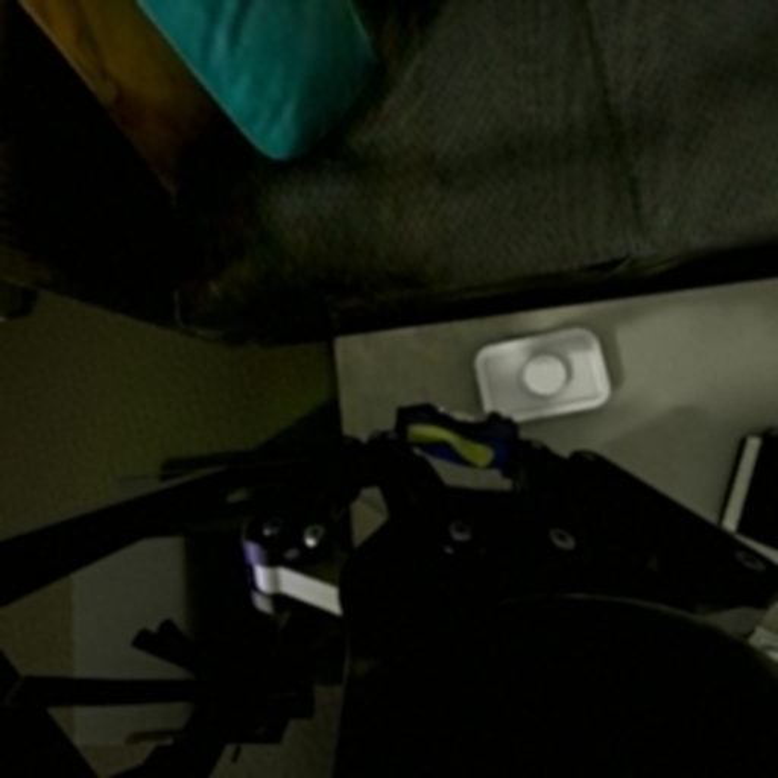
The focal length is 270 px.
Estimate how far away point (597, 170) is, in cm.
47.2
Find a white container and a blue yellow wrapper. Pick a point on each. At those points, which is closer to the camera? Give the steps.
White container: pixel (546, 376), depth: about 34.7 cm
Blue yellow wrapper: pixel (444, 433), depth: about 13.6 cm
Depths: 13.6 < 34.7
Closer to the camera: blue yellow wrapper
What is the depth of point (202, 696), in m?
0.18
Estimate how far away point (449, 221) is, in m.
0.45
